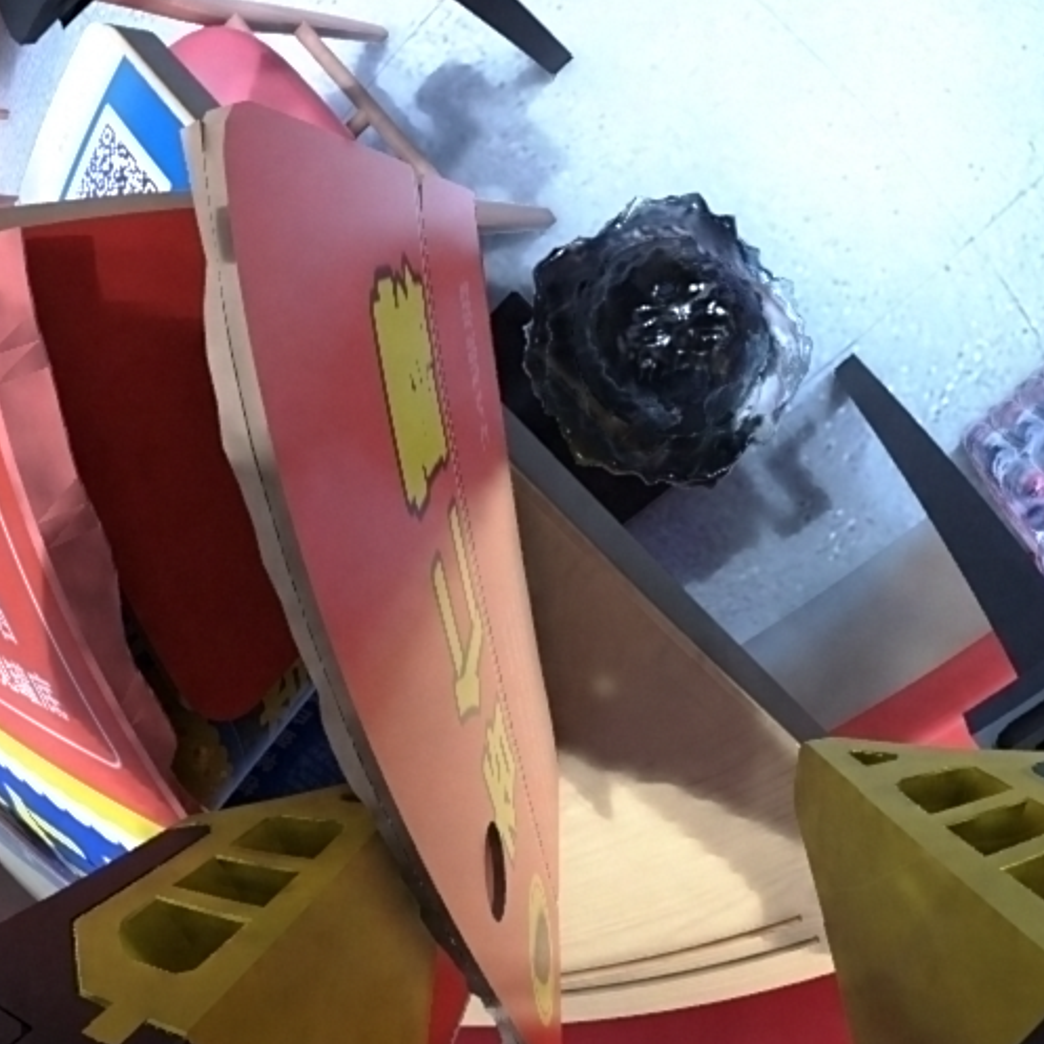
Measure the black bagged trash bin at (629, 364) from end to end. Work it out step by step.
Real size ≈ 28.1 cm
Opposite edges: (555, 417), (778, 275)
Size in pixels = √((778 − 555)² + (417 − 275)²) = 264 px
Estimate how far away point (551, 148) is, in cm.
83.7
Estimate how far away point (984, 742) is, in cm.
17.3
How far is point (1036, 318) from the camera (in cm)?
76.6
